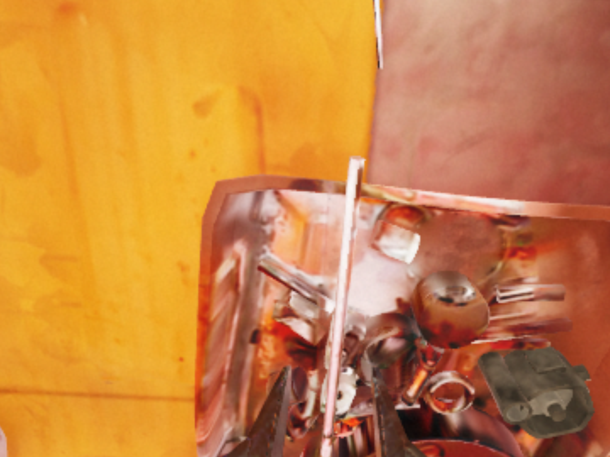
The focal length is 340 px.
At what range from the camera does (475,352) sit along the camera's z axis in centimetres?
23.7

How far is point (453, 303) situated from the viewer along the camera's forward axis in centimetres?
19.7

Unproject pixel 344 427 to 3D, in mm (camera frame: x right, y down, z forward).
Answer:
(30, 145, 262)

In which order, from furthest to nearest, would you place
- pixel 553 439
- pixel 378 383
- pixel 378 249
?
pixel 553 439
pixel 378 249
pixel 378 383

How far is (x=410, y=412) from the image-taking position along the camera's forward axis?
24.5cm

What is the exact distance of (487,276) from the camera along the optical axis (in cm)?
21.3

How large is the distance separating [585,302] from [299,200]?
20.0 cm

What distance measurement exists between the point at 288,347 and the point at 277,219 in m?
0.097

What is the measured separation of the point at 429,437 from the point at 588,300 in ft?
0.453

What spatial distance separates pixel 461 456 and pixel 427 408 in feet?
0.154

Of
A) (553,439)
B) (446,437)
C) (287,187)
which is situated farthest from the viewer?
(553,439)

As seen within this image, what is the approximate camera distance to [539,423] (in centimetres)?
21.6

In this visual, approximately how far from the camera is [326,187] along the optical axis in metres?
0.170

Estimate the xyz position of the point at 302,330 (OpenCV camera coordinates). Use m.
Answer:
(-0.001, 0.066, 0.231)

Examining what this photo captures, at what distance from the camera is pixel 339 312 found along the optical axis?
190mm

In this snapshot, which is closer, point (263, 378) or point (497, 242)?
point (497, 242)

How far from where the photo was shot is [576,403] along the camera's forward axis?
20.8 centimetres

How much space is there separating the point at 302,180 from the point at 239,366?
159 millimetres

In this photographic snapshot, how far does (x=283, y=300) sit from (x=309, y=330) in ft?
0.085

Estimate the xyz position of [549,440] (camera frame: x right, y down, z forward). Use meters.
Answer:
(0.188, 0.163, 0.257)

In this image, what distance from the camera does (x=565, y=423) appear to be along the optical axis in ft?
0.689

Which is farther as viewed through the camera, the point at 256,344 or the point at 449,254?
the point at 256,344

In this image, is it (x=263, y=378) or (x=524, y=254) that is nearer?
(x=524, y=254)
